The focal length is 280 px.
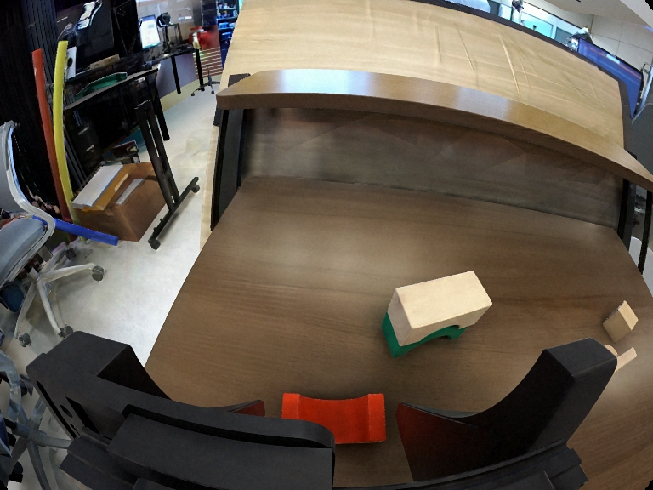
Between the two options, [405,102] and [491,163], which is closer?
[405,102]

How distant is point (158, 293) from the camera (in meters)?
1.034

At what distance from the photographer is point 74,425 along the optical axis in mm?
30

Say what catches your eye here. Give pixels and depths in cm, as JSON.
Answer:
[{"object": "natural wood arch block", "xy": [417, 308], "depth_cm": 15.3}, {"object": "wood cube block", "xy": [612, 326], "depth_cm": 17.3}]

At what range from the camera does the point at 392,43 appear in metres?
0.315

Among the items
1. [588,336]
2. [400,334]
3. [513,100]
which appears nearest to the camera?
[400,334]

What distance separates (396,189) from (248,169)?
20.1 centimetres

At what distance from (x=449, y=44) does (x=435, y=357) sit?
16.08 inches

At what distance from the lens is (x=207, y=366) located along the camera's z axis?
18.3cm

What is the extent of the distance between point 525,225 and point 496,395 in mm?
239

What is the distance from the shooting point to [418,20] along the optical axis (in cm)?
30.3

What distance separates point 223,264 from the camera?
0.830ft

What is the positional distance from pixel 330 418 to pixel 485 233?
0.850 feet

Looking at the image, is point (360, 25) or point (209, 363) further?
point (360, 25)

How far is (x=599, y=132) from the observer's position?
28.3 cm

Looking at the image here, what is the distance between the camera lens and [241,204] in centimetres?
31.9

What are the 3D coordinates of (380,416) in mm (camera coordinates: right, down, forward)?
(31, 98, 136)

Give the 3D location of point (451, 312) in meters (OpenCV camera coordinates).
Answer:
(0.075, 0.040, 0.150)
